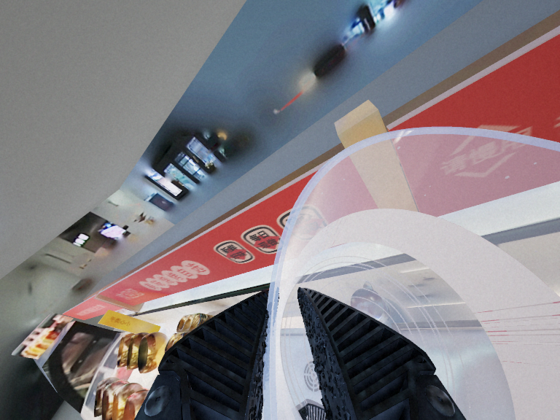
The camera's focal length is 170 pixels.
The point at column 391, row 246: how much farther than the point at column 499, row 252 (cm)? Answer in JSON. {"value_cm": 9.7}
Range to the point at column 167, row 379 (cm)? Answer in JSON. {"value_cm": 4.3}
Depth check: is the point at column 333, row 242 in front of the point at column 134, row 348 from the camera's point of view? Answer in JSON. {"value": true}
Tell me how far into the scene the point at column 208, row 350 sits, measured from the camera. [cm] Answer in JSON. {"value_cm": 5.0}
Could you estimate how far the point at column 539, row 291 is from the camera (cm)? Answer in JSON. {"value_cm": 18.9}
